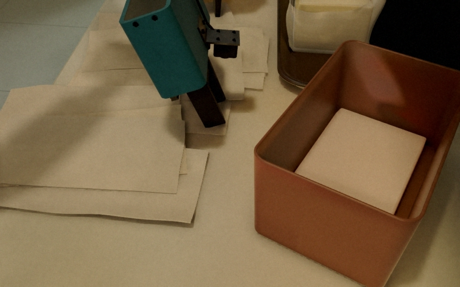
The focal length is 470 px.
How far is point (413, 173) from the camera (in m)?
0.476
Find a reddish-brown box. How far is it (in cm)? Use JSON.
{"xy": [434, 93], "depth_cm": 47.1}
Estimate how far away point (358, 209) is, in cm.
32.9
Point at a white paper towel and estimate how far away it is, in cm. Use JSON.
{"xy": [143, 208], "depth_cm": 43.7}
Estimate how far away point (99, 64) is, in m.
0.607
